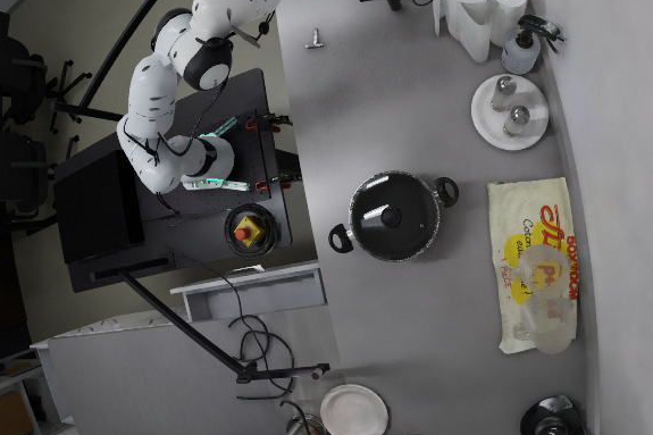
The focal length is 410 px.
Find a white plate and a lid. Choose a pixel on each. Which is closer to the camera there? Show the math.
White plate: pixel (337, 413), depth ≈ 131.1 cm
Lid: pixel (391, 202), depth ≈ 105.8 cm
Depths: 105.8 < 131.1
Closer: lid
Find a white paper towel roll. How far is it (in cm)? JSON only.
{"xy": [513, 9], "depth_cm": 80.9}
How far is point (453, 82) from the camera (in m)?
1.107
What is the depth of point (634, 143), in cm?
59.1
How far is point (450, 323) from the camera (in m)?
1.200
